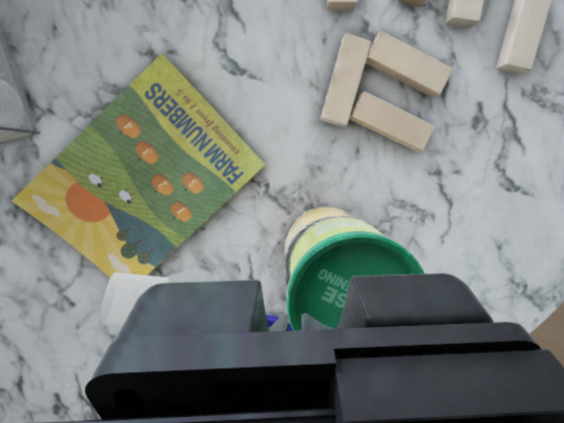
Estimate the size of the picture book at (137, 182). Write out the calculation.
Real span ~ 18.9 cm
Endpoints: (73, 246), (213, 109)
Apparent span = sqrt((213 - 73)**2 + (246 - 109)**2) = 196 px
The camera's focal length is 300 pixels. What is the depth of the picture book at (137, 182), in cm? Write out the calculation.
Distance from the camera = focal length * real span / apparent span = 300 * 18.9 / 196 = 28.9 cm
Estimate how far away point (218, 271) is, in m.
0.309
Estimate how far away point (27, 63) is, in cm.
27.1
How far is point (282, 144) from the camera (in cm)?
29.1
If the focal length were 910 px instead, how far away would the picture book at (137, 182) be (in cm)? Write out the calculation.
Distance from the camera = focal length * real span / apparent span = 910 * 18.9 / 196 = 87.8 cm
